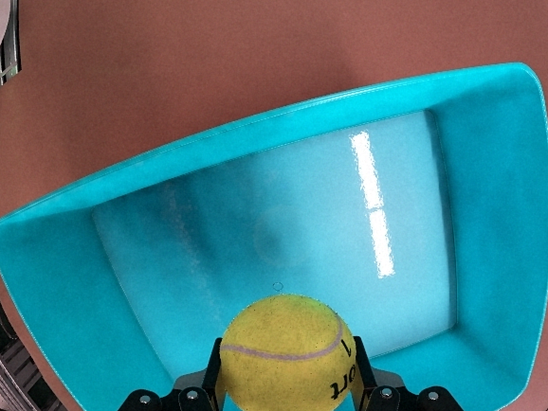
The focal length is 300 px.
nearest pick (point x=95, y=250, point x=514, y=116)	Point x=514, y=116.
camera-to-tennis ball located at x=289, y=333 distance	11cm.
farther from camera (point x=343, y=353 vs point x=489, y=217)	Point x=489, y=217.
spatial distance the tennis ball located at x=289, y=333 to point x=95, y=250	19cm.
sensor-to-point x=127, y=126 distance	31cm.
point x=489, y=217–point x=127, y=126 distance	36cm.
